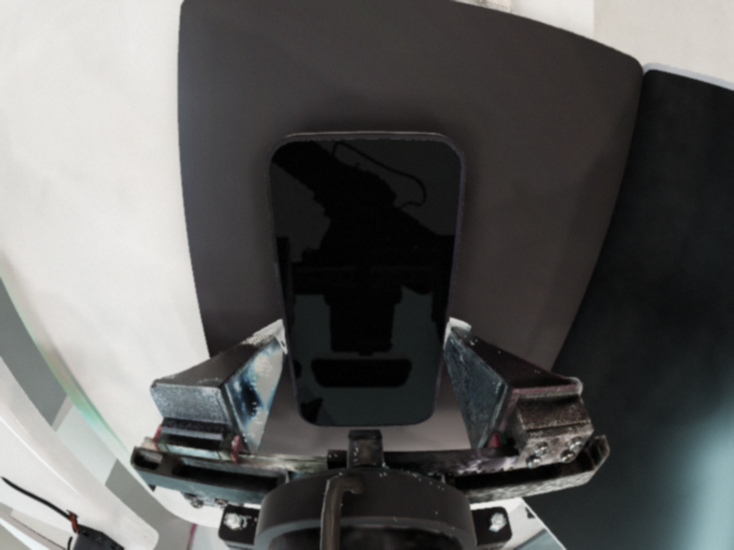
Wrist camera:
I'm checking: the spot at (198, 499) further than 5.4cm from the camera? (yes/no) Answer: yes
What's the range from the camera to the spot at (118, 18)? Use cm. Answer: about 12.5cm
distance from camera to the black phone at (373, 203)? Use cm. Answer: about 14.4cm
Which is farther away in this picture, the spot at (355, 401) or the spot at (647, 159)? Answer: the spot at (355, 401)
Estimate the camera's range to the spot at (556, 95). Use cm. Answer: about 13.6cm
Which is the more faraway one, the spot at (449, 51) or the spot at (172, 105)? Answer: the spot at (172, 105)
